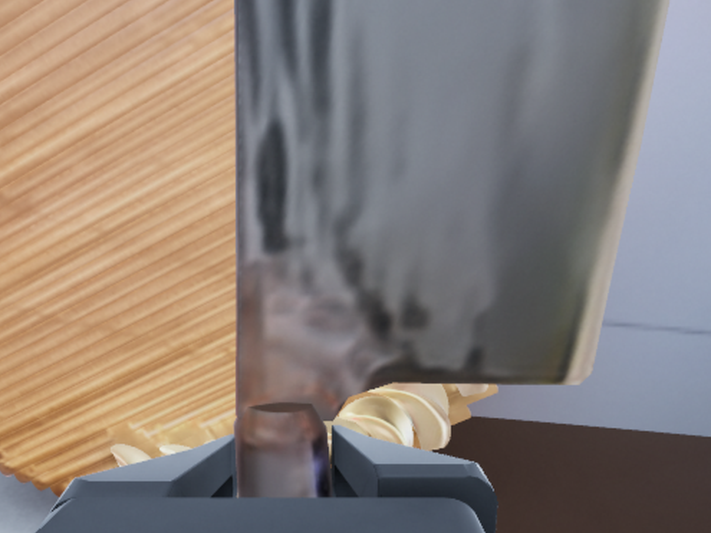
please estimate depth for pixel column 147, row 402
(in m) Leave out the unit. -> 0.330
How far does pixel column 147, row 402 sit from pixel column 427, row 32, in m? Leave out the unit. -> 0.280
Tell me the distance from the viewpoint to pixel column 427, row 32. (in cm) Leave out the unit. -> 13.1
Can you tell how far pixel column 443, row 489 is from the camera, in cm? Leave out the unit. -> 9.5
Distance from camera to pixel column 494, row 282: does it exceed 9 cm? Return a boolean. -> true
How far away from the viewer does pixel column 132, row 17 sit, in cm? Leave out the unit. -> 25.6
